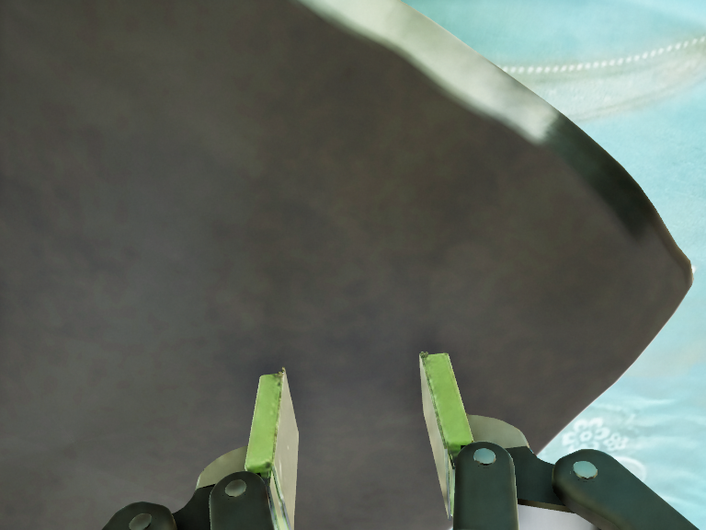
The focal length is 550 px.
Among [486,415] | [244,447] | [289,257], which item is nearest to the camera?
[244,447]

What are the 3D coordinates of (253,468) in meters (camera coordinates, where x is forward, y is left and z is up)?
(0.124, 0.022, -0.046)

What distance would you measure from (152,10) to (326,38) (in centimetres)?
4.3

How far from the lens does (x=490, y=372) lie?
175 millimetres

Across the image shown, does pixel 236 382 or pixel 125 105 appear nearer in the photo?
pixel 125 105

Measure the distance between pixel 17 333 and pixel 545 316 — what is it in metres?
0.155

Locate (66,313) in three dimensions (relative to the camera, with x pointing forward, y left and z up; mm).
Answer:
(157, 81, -14)

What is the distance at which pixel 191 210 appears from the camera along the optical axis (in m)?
0.150

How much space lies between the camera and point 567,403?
17.9 cm

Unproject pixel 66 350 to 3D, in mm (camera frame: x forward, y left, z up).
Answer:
(163, 85, -25)

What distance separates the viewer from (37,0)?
12.6 centimetres

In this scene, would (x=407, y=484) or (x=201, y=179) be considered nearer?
(x=201, y=179)

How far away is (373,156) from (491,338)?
67 mm

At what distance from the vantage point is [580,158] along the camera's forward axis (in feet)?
0.506

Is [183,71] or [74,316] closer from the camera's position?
[183,71]

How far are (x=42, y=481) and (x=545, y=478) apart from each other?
166 millimetres

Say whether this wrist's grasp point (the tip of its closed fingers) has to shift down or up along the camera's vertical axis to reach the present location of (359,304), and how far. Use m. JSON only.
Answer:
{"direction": "up", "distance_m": 0.025}

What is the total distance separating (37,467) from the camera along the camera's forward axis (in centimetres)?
18.6

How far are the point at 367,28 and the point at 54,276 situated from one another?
0.107 metres

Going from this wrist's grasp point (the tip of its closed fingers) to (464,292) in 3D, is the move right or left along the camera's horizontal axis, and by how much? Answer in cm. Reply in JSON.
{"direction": "right", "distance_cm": 3.2}

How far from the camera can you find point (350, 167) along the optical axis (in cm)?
15.0

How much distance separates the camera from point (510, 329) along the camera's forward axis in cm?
16.9

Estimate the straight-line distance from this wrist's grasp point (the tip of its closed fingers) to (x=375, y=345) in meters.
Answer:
0.014

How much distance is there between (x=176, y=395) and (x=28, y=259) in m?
0.059

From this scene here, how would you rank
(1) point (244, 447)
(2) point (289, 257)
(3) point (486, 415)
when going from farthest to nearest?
(3) point (486, 415) > (2) point (289, 257) > (1) point (244, 447)

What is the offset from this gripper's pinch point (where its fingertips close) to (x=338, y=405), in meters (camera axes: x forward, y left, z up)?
(0.013, 0.006, -0.008)

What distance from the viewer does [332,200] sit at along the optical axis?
5.97 inches
